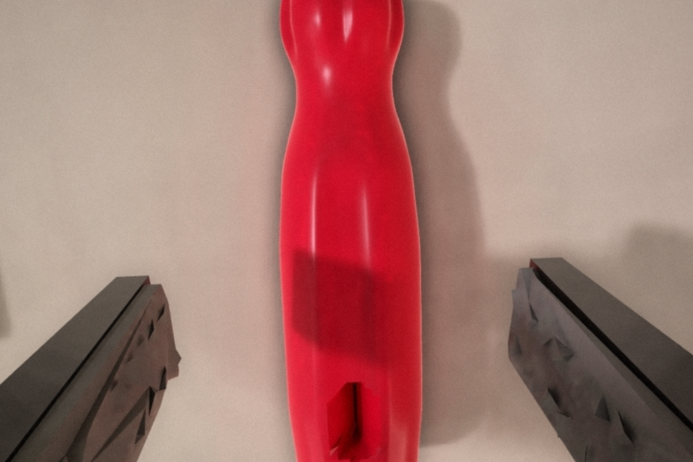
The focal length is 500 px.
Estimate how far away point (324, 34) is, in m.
0.086
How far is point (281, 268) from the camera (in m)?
0.098
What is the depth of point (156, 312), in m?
0.064
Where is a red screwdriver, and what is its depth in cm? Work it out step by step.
Position in the image: (355, 313)
Edge pixels: (279, 237), (418, 232)
Size in the image = √((418 − 279)² + (237 − 232)²) = 139 px
True size ≈ 2.7 cm
Distance = focal length × true size ÷ size in the image = 500 × 2.7 ÷ 139 = 9.7 cm
